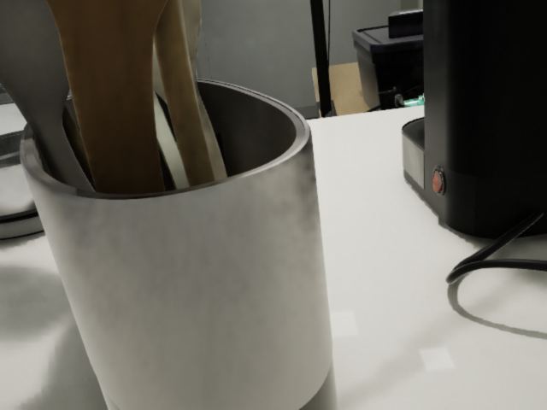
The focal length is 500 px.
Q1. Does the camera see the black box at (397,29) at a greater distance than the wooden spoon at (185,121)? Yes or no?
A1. Yes.

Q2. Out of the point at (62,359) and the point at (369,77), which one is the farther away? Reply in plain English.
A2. Comparing the point at (62,359) with the point at (369,77), the object at greater depth is the point at (369,77).

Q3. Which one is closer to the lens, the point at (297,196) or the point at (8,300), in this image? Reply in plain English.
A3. When the point at (297,196) and the point at (8,300) are compared by distance to the camera, the closer is the point at (297,196).

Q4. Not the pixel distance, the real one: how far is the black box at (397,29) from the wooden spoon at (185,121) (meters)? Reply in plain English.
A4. The wooden spoon at (185,121) lies at a distance from the black box at (397,29) of about 1.146 m.

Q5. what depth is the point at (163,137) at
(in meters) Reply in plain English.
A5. In this image, the depth of the point at (163,137) is roughly 0.283 m.

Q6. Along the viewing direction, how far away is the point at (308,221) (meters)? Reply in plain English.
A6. The point at (308,221) appears at a camera distance of 0.159 m.

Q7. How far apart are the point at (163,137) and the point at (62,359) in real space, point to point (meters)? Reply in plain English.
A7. The point at (163,137) and the point at (62,359) are 0.137 m apart.

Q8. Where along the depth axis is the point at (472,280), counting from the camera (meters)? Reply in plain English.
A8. The photo places the point at (472,280) at a depth of 0.299 m.

